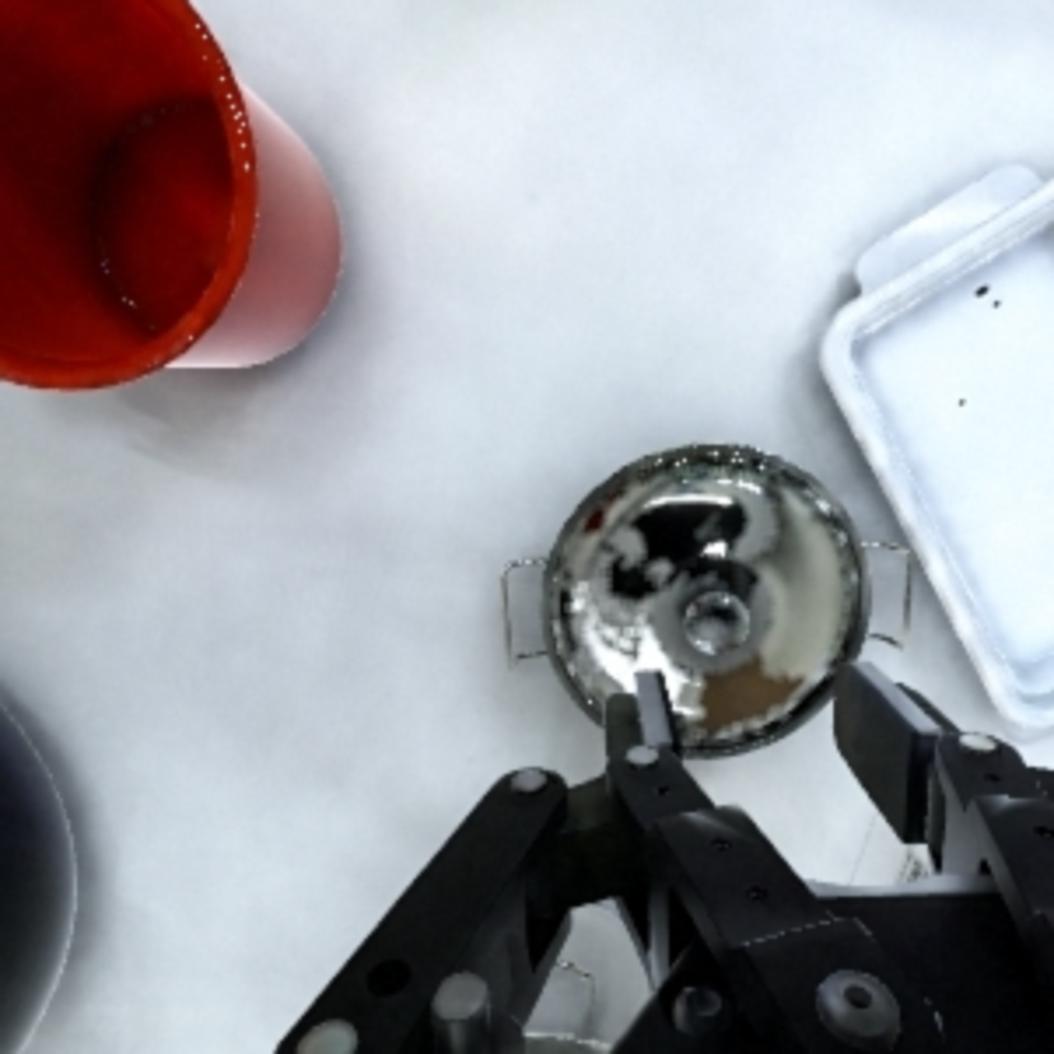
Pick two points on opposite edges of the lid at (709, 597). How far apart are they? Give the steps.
Real size ≈ 9.3 cm
Endpoints: (567, 540), (847, 652)
Size in pixels = √((847 − 567)² + (652 − 540)²) = 302 px
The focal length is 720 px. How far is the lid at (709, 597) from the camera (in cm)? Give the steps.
Depth = focal length × real size / size in pixels = 720 × 9.3 / 302 = 22.2 cm
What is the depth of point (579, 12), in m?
0.212
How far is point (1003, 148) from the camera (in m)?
0.222
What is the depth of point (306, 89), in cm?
21.6
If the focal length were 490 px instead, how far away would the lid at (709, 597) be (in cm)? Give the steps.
Depth = focal length × real size / size in pixels = 490 × 9.3 / 302 = 15.1 cm
